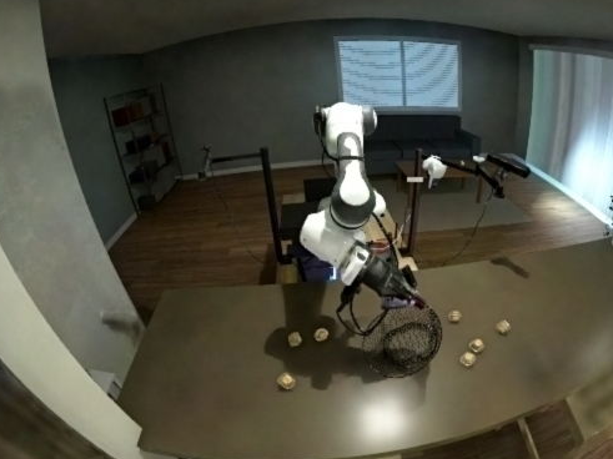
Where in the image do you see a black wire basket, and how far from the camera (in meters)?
(413, 324), 0.759 meters

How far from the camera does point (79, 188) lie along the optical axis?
1.236 metres

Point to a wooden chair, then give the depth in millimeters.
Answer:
[577,405], 688 millimeters

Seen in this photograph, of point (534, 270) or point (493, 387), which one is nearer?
point (493, 387)

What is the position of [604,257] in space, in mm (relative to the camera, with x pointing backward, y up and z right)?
(-960, -130, 1473)

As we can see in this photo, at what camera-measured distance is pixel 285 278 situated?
1397 mm

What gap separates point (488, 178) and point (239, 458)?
1178 millimetres

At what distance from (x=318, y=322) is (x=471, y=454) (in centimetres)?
123.4

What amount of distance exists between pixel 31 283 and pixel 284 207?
1.449 meters

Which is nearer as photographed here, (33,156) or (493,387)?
(493,387)

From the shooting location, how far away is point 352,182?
0.656 meters

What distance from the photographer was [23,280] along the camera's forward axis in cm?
82.2

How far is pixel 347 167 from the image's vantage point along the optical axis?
686mm

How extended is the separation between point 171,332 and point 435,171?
118.5cm

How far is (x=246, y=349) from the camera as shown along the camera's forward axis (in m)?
0.835

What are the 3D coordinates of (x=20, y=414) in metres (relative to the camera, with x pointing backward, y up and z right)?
(-0.226, -0.267, -0.400)

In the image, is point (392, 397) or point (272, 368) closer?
point (392, 397)

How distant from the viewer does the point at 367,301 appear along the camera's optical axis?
38.47 inches

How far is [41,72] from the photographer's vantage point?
87.9 centimetres
